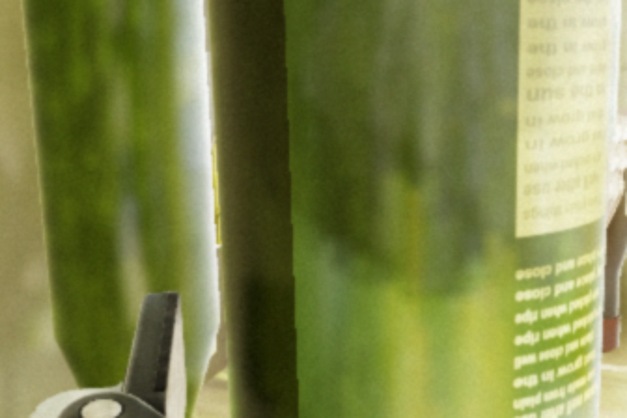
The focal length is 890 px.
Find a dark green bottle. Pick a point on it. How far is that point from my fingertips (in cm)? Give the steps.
Where the fingertips would meet: at (409, 295), depth ≈ 17.0 cm
Dark green bottle: at (103, 146), depth ≈ 26.9 cm
Ahead = object depth - fingertip depth = 26.9 - 17.0 = 9.9 cm
Right of the fingertips ≈ -7.6 cm
Down from the fingertips ≈ -4.0 cm
Straight-line distance = √(ahead² + right² + down²) = √(9.9² + (-7.6)² + (-4.0)²) = 13.1 cm
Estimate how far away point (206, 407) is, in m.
0.571
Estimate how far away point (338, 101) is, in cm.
12.5
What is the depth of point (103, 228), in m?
0.275
